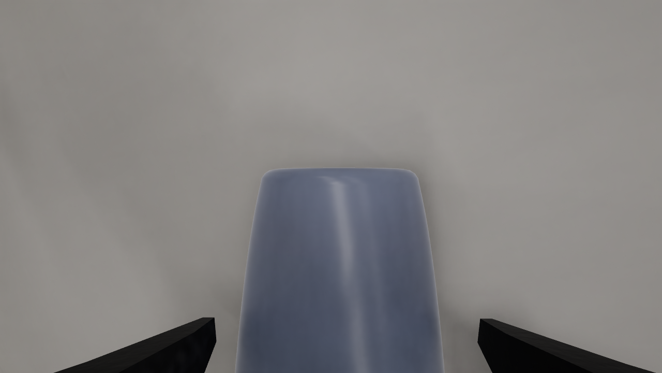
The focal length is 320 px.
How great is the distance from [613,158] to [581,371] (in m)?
0.082

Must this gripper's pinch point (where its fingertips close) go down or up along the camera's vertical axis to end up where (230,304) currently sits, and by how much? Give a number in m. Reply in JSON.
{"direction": "down", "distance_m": 0.020}

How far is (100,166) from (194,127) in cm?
7.6

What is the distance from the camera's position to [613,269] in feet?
0.389

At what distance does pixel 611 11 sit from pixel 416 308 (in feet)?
0.390

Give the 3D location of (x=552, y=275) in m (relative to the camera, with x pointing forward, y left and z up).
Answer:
(0.125, -0.086, -0.035)

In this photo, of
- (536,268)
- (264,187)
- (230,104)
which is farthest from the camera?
(230,104)

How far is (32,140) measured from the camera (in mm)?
213

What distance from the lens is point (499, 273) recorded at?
0.131 meters

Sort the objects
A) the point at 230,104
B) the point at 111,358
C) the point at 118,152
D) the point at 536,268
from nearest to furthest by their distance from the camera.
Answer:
the point at 111,358 < the point at 536,268 < the point at 230,104 < the point at 118,152

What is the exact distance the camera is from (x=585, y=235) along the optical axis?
120mm

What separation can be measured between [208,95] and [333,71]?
6.8 cm

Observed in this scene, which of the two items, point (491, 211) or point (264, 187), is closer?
point (264, 187)

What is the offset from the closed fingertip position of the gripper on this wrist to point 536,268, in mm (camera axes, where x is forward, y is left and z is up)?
(19, -76, 14)

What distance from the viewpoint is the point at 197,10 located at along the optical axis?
0.160 metres

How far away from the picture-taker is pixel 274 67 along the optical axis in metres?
0.151

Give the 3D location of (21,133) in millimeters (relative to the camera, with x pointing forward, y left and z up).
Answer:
(216, 208, 36)

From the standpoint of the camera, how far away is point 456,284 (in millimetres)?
137

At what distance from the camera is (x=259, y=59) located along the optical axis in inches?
6.01

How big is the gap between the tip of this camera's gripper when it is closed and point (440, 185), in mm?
67

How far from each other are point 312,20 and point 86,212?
0.185 metres

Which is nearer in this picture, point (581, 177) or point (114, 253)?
point (581, 177)

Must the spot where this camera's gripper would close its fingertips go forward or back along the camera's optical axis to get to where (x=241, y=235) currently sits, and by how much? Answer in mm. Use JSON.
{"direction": "forward", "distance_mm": 62}

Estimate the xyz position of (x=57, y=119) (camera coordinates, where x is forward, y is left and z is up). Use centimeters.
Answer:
(20.3, 17.3, 4.2)

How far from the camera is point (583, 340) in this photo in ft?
0.410
